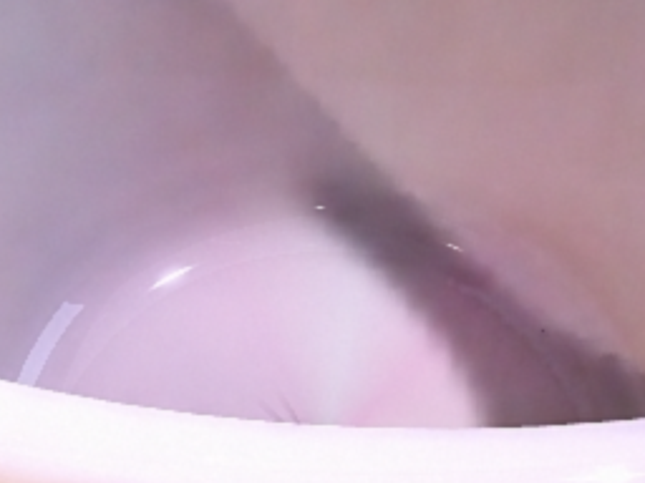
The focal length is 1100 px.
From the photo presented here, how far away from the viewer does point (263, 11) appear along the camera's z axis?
10.4 centimetres

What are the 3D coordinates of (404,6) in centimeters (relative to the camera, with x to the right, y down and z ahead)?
(0.8, -2.2, 10.3)

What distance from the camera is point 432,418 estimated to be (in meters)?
0.11

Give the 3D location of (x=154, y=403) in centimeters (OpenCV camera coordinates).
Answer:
(-1.7, 1.6, 10.8)

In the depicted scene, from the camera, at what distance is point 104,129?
0.10 meters

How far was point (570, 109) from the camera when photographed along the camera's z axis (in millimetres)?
102

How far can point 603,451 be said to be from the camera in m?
0.02

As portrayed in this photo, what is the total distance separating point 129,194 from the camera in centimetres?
11.2

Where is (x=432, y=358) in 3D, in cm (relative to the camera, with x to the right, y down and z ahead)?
(1.1, 1.2, 11.2)

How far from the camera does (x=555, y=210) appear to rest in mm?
110

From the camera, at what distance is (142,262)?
11.6cm

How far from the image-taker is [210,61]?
0.11m
